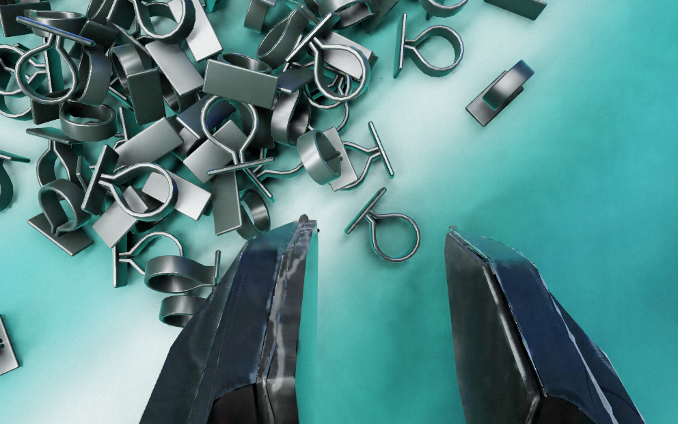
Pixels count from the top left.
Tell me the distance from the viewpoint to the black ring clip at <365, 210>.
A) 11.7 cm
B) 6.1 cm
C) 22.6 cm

A)

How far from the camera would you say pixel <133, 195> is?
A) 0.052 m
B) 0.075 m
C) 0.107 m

C)

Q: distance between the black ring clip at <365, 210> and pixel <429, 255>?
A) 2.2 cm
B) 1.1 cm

A)

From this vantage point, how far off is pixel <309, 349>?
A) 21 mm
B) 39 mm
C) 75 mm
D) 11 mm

C)

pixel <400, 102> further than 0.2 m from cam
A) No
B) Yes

A)

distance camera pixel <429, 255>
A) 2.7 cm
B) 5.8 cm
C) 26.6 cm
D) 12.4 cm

D)

